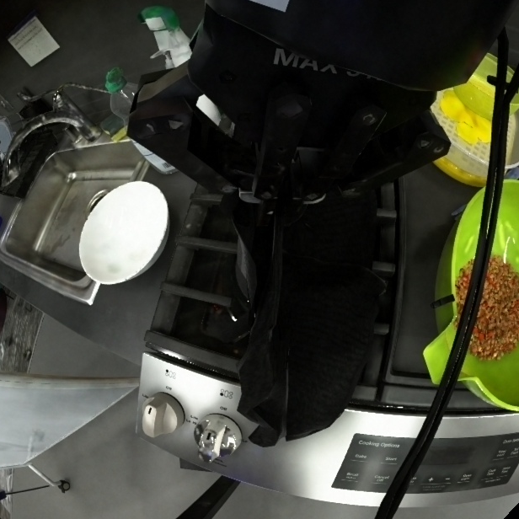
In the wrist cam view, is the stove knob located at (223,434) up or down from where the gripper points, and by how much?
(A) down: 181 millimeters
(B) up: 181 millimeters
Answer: (A) down: 181 millimeters
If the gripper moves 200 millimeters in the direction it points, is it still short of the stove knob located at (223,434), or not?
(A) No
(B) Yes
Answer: (A) No
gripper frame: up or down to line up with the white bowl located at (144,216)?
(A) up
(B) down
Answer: (A) up
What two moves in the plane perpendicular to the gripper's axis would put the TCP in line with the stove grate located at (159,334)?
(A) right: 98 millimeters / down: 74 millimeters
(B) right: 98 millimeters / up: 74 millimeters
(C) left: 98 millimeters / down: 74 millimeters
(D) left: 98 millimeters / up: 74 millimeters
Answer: (C) left: 98 millimeters / down: 74 millimeters
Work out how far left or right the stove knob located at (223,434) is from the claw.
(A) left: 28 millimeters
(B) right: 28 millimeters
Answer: (A) left: 28 millimeters
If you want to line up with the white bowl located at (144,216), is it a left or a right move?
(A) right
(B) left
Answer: (B) left
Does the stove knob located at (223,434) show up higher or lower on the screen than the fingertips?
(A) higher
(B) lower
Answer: (B) lower
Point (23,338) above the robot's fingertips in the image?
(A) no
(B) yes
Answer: (A) no
